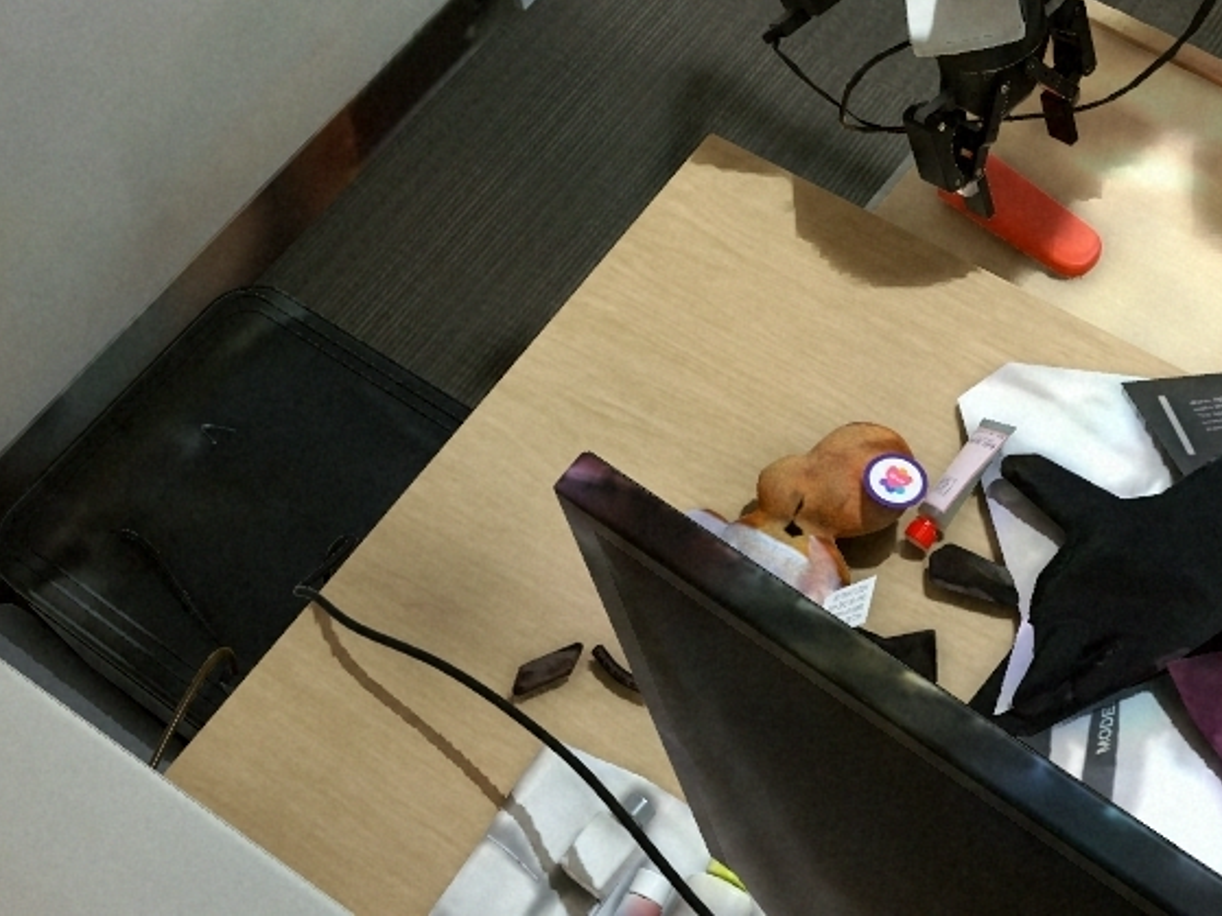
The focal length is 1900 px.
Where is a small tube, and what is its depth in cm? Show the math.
Pixel: (938, 497)
Endpoints: (914, 543), (999, 422)
Size in pixels = √((999 - 914)² + (543 - 422)²) = 148 px
Actual size ≈ 8.7 cm
Distance from the camera = focal length · actual size / size in pixels = 1900 · 8.7 / 148 = 111.7 cm
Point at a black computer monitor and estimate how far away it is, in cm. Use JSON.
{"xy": [809, 720], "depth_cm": 51.4}
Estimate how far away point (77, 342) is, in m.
1.944
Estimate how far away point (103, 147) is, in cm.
185.3
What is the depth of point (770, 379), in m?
1.141
